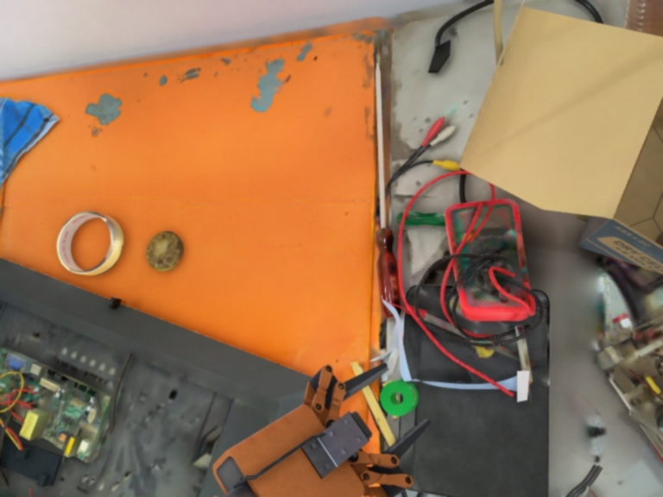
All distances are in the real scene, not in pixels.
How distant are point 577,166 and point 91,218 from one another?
620 mm

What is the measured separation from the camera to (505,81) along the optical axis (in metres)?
0.464

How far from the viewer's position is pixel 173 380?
62.6 cm

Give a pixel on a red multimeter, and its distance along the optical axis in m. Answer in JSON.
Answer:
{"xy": [496, 292], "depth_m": 0.516}

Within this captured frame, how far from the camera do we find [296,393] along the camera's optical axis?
1.932 ft

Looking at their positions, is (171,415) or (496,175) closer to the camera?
(496,175)

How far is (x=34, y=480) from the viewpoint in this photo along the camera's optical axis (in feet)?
2.111

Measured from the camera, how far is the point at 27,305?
68.5 centimetres

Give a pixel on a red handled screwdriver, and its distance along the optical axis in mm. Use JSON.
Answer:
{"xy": [385, 278], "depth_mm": 601}

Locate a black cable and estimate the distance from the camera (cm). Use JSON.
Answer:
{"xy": [438, 58], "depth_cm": 65.2}

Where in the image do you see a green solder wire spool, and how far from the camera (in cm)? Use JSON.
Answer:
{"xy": [389, 398], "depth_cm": 52.8}

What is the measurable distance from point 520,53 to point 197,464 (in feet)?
1.781

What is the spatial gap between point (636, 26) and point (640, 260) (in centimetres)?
24.8

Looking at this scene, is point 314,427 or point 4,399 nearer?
point 314,427

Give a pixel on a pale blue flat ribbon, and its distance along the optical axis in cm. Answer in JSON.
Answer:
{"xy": [522, 389], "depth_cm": 50.6}

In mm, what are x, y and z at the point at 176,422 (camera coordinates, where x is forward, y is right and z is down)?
(615, -181, 203)

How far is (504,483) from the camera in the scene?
0.514 m

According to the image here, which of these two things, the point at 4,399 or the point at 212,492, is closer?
the point at 212,492

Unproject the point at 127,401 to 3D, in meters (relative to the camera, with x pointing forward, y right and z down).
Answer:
(0.635, -0.246, 0.184)

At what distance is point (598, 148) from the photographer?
17.54 inches

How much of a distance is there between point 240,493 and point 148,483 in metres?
0.304

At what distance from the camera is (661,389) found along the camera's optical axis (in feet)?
1.684
